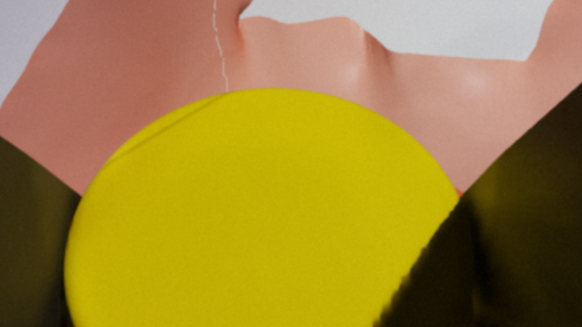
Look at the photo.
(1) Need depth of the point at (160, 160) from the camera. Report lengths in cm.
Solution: I'd estimate 7.8 cm.
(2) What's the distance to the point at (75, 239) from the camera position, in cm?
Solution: 7.3 cm or so.
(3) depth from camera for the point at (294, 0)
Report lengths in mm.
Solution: Looks like 324 mm.
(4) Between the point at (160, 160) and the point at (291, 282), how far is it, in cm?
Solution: 1.9 cm or so.
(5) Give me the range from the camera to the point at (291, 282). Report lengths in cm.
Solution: Depth: 6.9 cm.
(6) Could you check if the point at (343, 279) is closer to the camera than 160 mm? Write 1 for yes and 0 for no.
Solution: 1
